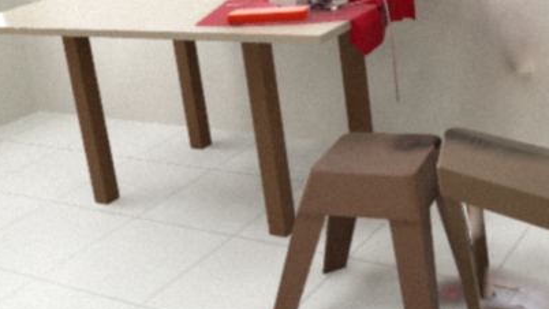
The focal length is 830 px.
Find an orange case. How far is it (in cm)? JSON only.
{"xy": [286, 15], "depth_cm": 227.1}
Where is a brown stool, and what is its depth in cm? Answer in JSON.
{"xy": [396, 189], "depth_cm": 203.2}
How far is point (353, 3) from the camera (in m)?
2.346
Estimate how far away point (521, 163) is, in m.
1.962
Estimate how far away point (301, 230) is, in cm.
211.8
